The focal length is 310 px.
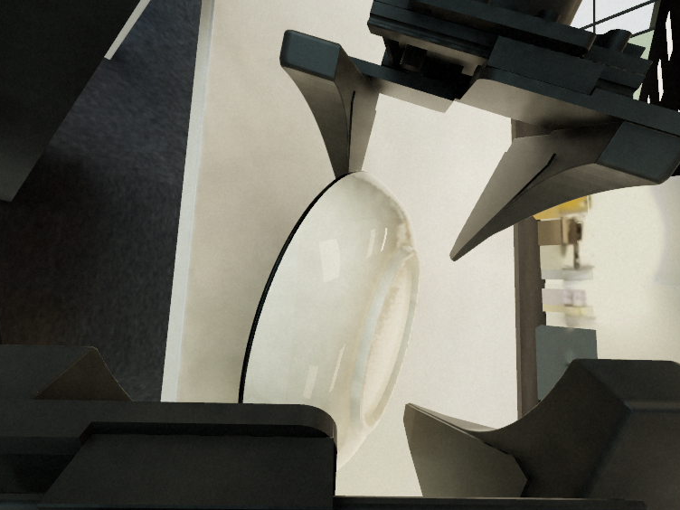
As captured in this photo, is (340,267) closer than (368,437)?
Yes

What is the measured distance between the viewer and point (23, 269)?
635 millimetres

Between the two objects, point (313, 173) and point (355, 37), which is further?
point (355, 37)

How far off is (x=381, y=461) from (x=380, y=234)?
23.9 cm

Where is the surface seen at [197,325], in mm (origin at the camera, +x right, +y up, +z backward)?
(-72, -35, -156)

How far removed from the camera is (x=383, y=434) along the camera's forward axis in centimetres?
28.3

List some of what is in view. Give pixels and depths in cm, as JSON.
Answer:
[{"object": "white plate", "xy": [331, 329], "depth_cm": 11.7}]

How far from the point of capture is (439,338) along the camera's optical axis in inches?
15.41

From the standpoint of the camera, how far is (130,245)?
78.2 cm

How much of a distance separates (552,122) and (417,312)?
25.7 cm

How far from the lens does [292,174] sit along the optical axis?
0.209m

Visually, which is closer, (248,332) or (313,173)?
(248,332)

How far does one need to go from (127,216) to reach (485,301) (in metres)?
0.848

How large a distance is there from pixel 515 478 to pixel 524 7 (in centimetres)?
13.3

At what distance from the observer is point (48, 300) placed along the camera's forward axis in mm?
662

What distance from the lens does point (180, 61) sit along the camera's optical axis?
0.894 m

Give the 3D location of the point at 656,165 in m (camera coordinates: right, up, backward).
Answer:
(0.088, 0.025, -0.086)

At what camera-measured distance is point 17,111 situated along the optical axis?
0.284 m
